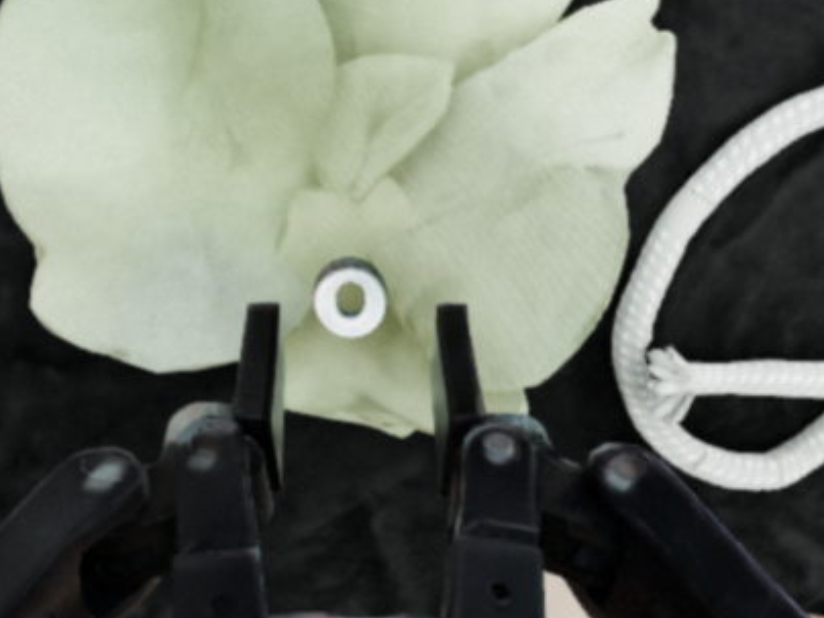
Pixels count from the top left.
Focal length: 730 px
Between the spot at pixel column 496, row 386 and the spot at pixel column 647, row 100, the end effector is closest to the spot at pixel column 496, row 386.
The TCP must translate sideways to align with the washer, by 0.006 metres right.
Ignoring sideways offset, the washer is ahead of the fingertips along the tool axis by 0.027 metres.
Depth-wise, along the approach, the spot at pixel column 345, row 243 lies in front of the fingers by 0.049 metres.
